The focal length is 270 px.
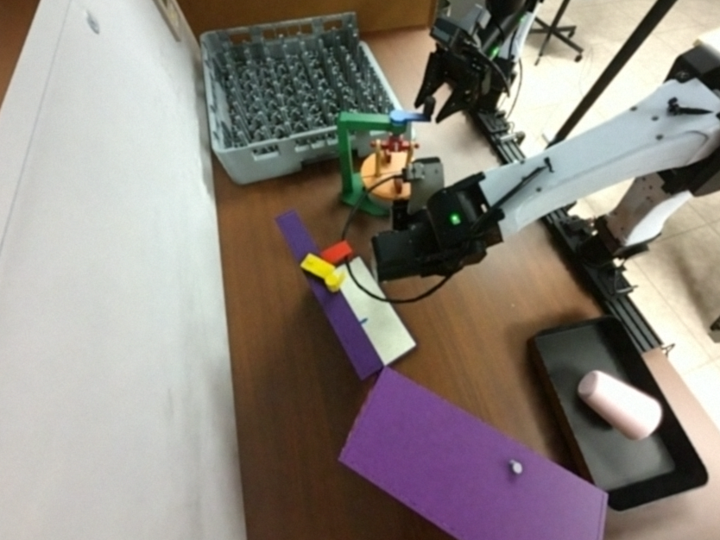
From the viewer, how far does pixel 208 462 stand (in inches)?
16.09

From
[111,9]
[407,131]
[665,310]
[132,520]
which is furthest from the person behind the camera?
[665,310]

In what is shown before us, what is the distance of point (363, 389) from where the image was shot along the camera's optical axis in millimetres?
512

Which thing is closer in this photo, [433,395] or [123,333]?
[433,395]

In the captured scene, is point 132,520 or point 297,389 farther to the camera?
point 297,389

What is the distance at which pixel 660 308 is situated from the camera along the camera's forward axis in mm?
1232

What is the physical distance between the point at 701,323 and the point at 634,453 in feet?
4.687

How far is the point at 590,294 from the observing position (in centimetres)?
54.6

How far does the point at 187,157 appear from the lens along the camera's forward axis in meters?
0.596

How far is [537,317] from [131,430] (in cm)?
64.1

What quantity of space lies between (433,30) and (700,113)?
313 millimetres

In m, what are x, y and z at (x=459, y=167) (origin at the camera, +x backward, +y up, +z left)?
(-0.688, 0.281, -0.279)

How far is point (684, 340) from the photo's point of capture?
3.851 feet

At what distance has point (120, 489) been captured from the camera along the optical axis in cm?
27.9

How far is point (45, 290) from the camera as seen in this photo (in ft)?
0.839

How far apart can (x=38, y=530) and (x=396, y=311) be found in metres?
0.451

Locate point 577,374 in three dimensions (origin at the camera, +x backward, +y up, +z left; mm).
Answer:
(-492, -193, -419)
